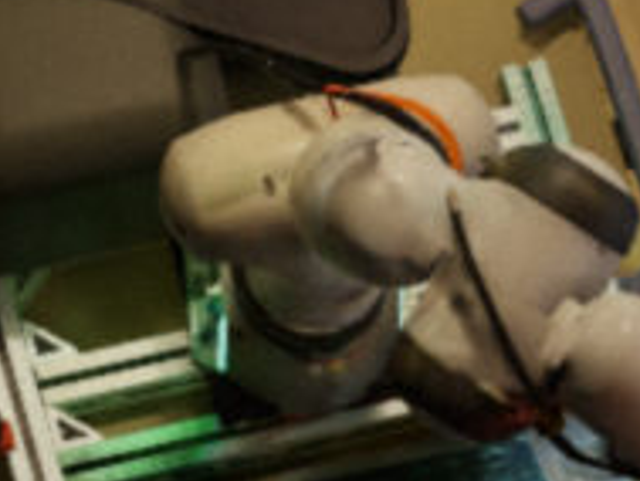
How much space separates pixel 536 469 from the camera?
4688 mm

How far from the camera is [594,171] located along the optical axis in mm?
4123

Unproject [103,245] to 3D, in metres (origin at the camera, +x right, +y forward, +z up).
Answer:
(-0.171, 4.745, -0.004)

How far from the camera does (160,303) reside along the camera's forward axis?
15.768 ft

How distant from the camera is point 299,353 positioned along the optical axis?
4.63m

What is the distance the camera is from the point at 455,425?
4121mm

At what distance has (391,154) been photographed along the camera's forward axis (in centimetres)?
417.9

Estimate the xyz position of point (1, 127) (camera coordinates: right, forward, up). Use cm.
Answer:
(-24.3, 459.7, 8.7)

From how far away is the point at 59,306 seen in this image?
15.746 ft

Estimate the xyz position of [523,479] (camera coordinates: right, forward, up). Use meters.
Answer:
(0.159, 4.680, -0.186)

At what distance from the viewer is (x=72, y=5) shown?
15.222ft

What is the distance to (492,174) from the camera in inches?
163.09
